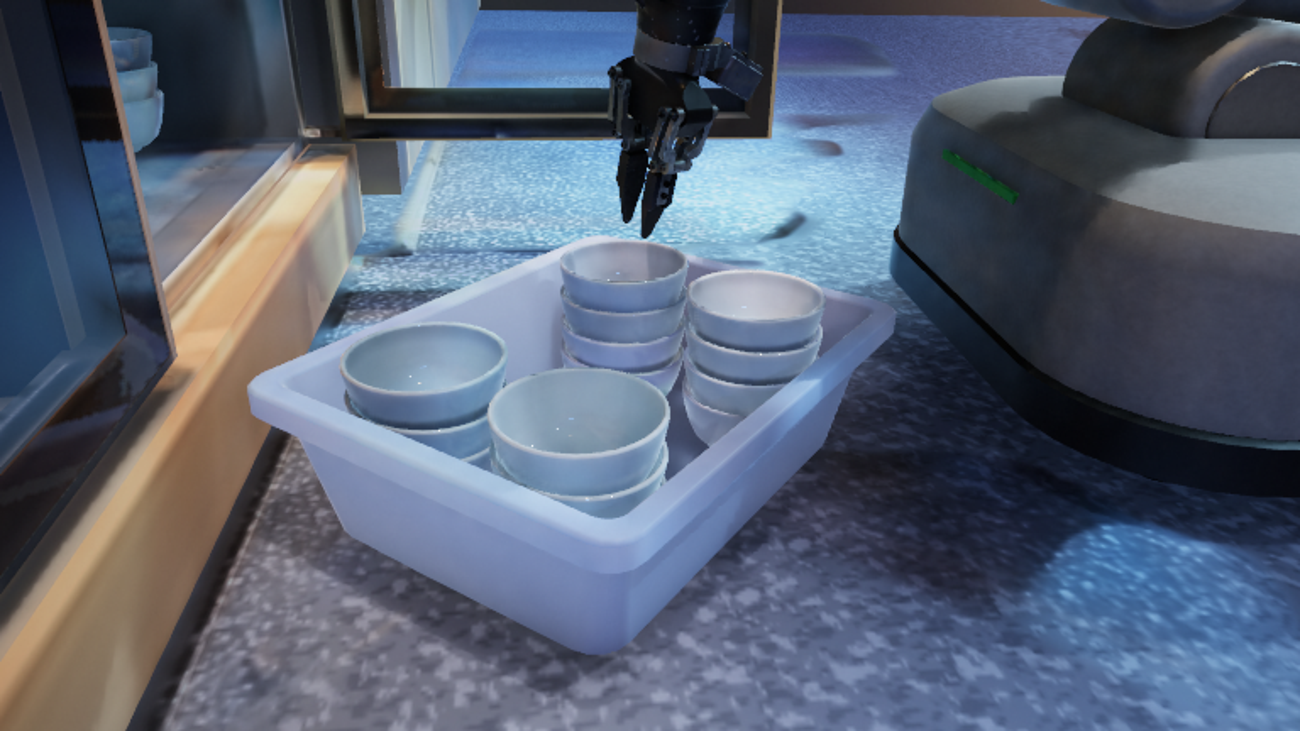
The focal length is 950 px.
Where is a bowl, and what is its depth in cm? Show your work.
Pixel: (638, 263)
Endpoints: (561, 276), (685, 276)
Span in the image = 685 - 561 = 124 px
Actual span ≈ 10.5 cm
Distance = focal length · actual span / span in the image = 950 · 10.5 / 124 = 80.4 cm
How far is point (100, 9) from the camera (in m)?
0.461
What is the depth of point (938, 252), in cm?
95.6
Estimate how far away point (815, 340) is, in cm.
75.7
